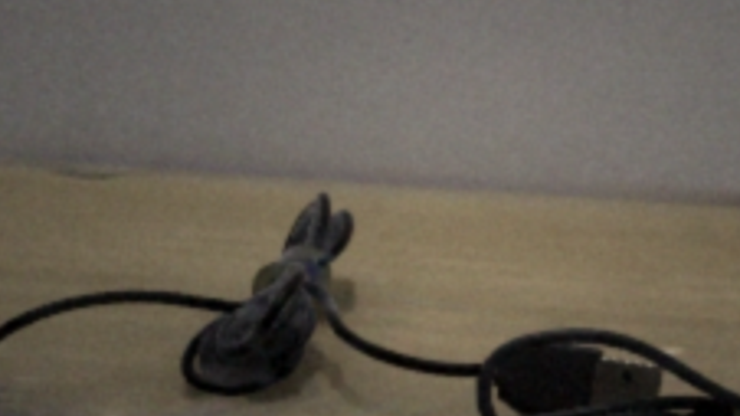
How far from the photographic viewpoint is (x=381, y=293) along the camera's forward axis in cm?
59.8

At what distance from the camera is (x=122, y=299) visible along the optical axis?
21.17 inches

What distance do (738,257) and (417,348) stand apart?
0.096 meters

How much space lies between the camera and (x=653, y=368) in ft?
1.605

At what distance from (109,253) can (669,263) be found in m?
0.140

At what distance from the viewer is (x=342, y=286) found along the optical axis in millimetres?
605

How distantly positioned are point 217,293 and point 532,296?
0.074m

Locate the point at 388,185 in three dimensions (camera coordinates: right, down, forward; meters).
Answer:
(0.005, -0.006, 0.694)

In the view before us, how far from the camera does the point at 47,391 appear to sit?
540 millimetres

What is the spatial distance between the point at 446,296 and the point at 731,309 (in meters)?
0.066

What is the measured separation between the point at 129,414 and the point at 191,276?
102 mm

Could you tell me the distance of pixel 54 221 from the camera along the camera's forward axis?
0.681 meters

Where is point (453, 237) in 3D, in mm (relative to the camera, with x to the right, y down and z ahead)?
(21, 7, 642)

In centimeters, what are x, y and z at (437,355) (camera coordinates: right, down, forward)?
(1.4, 3.1, 54.8)

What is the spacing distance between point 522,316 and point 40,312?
4.25 inches

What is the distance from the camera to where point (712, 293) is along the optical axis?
581 millimetres

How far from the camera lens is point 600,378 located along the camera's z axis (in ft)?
1.614

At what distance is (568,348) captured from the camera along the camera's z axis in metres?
0.493
